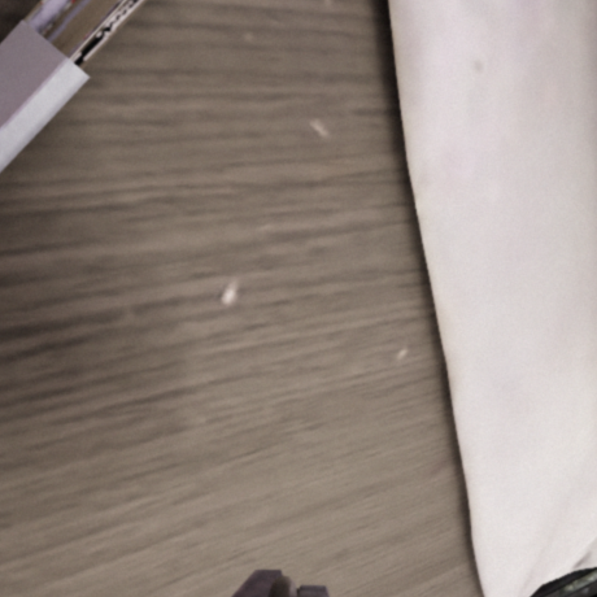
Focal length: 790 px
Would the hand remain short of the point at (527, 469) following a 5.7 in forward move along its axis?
No.
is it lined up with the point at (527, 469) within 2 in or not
No.
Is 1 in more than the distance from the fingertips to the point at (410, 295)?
No.
